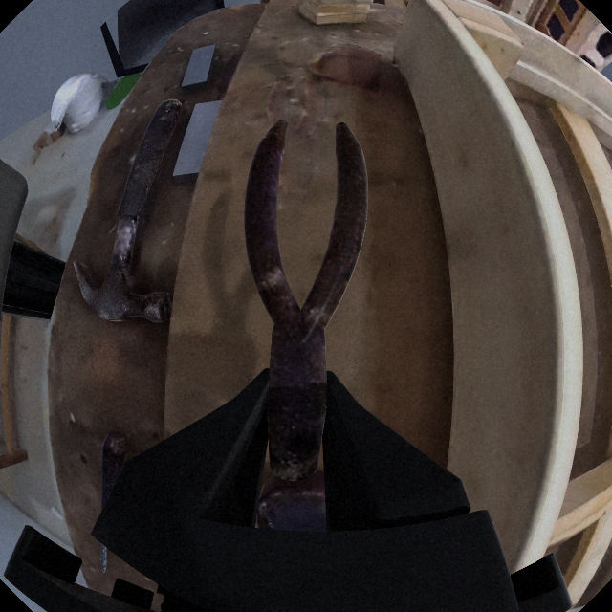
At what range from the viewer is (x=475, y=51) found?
0.111 metres

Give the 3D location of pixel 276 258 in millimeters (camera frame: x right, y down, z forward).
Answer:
(-11, -18, 105)

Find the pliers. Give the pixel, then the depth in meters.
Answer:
(302, 374), 0.099 meters

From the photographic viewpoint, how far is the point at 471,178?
0.486 ft

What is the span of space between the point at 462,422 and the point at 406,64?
0.348 metres

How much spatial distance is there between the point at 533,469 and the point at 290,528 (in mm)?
152

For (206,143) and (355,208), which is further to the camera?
(206,143)

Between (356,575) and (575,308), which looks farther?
(575,308)

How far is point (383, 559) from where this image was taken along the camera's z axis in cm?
3.0

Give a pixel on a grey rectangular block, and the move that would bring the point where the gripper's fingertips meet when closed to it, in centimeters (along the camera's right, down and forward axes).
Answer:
[201, 71], offset (-13.6, -34.3, 15.0)

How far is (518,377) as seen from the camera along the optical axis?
4.30 inches

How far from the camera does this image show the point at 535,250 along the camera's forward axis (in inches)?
3.88

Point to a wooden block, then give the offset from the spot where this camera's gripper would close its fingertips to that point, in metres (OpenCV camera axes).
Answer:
(337, 10), offset (0.048, -0.455, 0.129)

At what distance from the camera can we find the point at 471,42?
11.3 cm

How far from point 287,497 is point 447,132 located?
28.4 centimetres

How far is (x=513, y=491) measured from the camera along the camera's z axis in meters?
0.093

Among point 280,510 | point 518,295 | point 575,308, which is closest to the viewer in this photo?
point 575,308

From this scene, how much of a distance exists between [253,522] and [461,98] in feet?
0.853

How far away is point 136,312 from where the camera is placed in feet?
0.686

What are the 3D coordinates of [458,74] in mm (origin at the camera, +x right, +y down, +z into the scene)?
(108, -165, 132)
